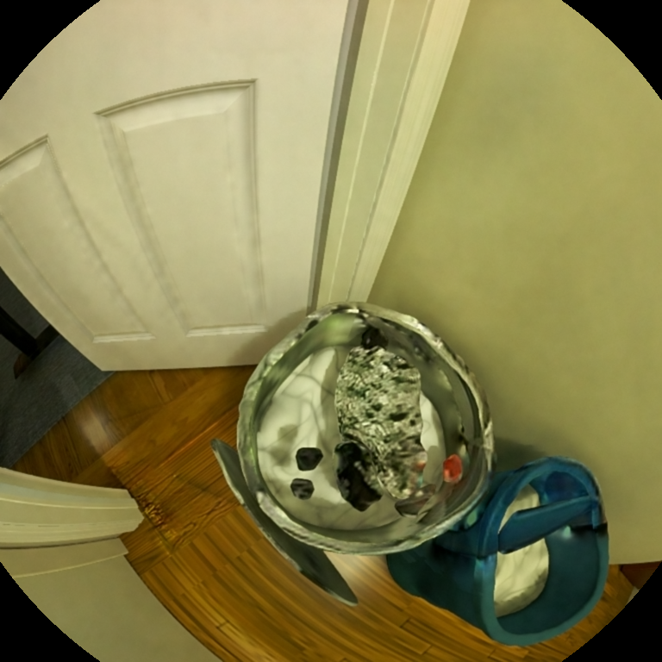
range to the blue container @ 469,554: 36.4 cm.
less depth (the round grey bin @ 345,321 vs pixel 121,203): Pixel 121,203.
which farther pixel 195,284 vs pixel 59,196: Pixel 195,284.
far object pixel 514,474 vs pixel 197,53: Pixel 514,474.
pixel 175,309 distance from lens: 62.2 cm.
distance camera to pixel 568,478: 38.8 cm.
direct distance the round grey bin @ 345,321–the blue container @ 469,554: 55.0 cm.
